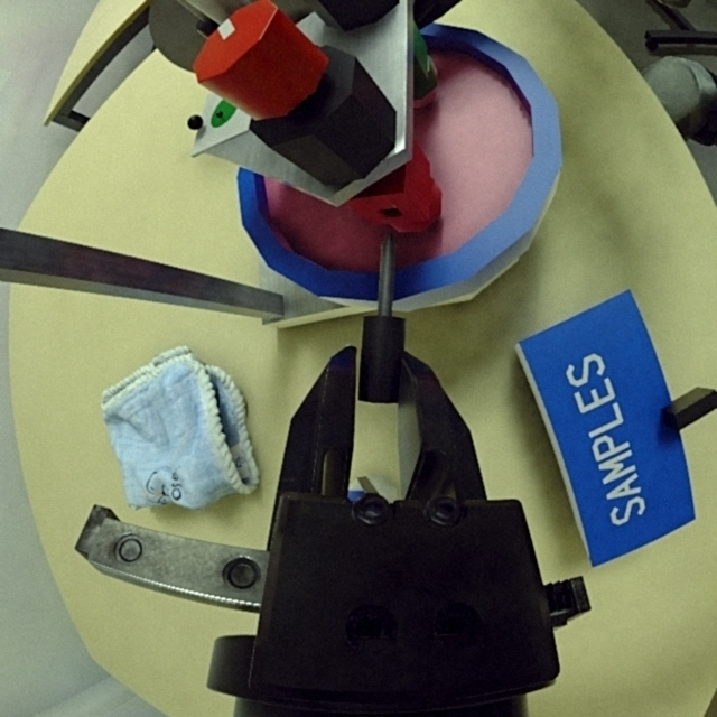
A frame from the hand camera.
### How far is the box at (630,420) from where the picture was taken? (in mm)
123mm

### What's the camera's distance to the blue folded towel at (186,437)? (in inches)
10in

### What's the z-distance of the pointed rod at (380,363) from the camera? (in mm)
112mm

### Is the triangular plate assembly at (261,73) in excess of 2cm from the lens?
Yes

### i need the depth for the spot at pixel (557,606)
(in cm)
6cm

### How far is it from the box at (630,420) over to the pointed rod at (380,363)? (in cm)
11cm

